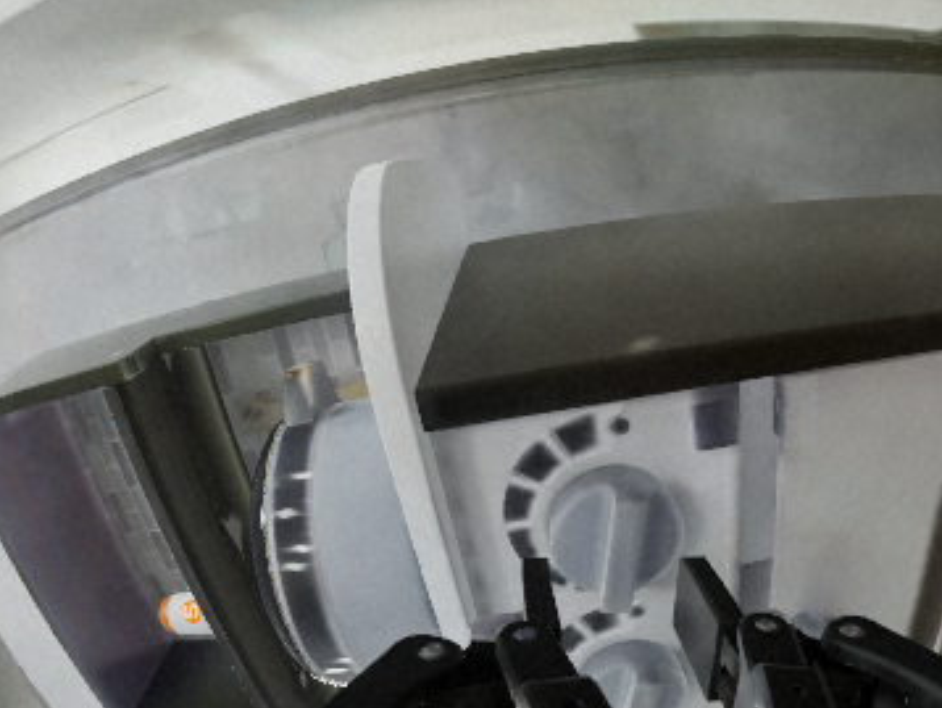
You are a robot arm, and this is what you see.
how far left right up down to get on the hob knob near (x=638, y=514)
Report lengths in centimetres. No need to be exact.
1cm right / 2cm up.
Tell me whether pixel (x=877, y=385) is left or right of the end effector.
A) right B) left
A
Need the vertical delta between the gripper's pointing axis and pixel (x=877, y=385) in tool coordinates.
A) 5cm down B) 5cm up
B
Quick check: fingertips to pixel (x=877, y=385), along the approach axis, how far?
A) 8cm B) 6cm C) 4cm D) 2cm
D
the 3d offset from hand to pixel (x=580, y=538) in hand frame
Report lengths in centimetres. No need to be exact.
1cm left / 1cm up / 2cm forward.
